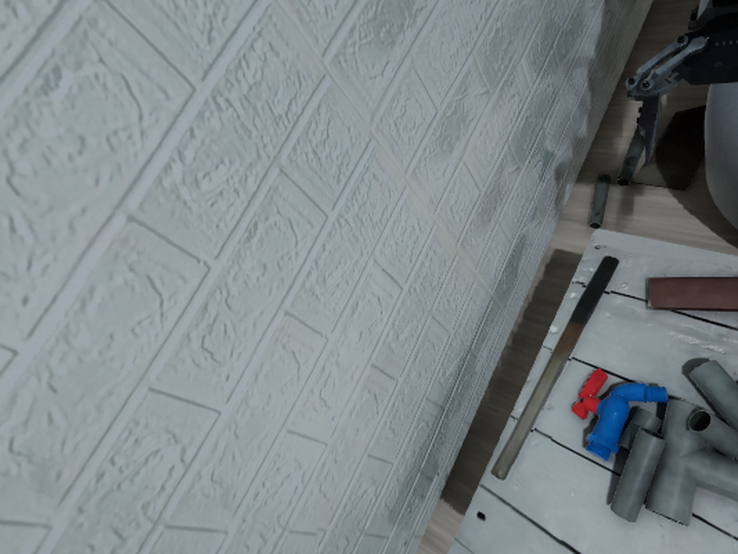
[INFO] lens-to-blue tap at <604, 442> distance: 41 cm
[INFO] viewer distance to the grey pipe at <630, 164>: 80 cm
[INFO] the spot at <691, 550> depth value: 37 cm
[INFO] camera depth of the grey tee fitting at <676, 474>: 37 cm
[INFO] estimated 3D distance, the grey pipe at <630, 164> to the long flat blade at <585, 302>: 46 cm
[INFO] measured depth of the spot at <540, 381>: 49 cm
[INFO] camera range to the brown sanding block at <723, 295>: 42 cm
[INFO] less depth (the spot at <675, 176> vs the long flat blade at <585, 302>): the long flat blade at <585, 302>
